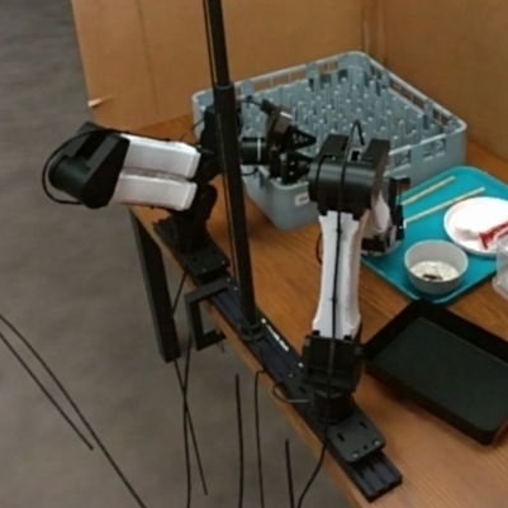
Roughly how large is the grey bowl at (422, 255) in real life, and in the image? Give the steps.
Physical span ≈ 11.5 cm
Edges: (406, 267), (466, 267)
Apparent span = 466 - 406 = 60 px
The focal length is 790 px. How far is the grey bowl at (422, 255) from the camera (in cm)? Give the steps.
Depth = focal length * physical span / apparent span = 790 * 11.5 / 60 = 151.4 cm
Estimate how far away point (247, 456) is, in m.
2.086
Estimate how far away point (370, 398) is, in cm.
129.5
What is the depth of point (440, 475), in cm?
117.6
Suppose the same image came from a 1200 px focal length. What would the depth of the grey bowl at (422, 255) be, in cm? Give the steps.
Depth = focal length * physical span / apparent span = 1200 * 11.5 / 60 = 230.0 cm
